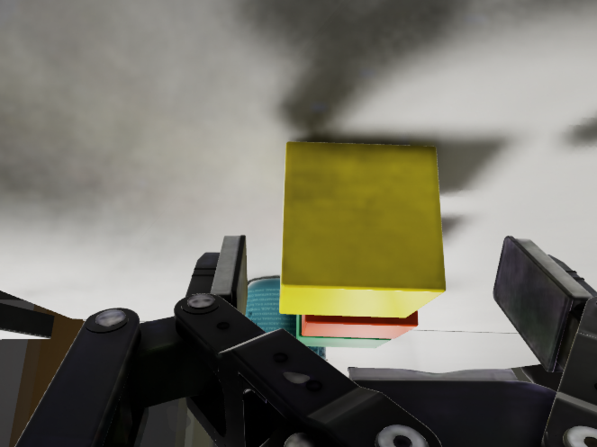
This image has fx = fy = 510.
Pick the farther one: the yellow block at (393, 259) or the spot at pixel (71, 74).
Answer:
The yellow block at (393, 259) sits farther back.
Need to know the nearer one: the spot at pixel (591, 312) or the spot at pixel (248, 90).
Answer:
The spot at pixel (591, 312), it seems.
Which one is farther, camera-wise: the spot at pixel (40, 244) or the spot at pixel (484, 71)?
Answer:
The spot at pixel (40, 244).
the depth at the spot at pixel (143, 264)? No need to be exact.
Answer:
About 33 cm.
